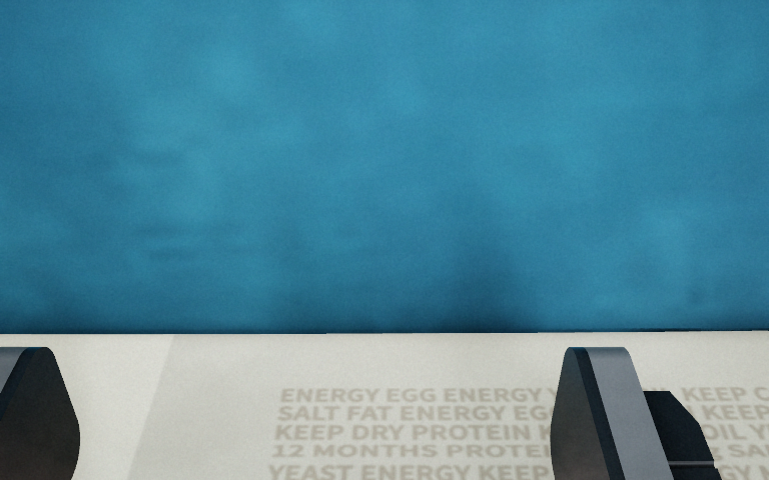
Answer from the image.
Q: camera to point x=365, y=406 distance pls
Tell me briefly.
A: 126mm.
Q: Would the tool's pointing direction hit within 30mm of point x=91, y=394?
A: nope
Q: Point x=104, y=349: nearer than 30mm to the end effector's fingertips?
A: nope
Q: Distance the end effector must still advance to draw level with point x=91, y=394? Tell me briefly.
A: About 16mm along the axis.
